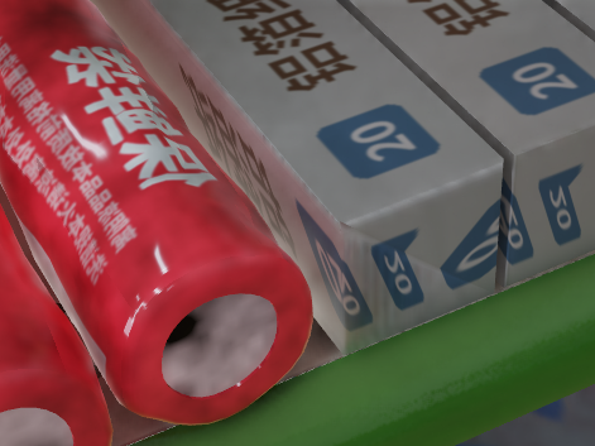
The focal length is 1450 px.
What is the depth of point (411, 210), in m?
0.34
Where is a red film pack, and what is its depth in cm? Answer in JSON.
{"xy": [84, 126], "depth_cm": 35.2}
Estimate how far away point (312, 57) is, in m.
0.38
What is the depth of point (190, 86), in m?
0.40
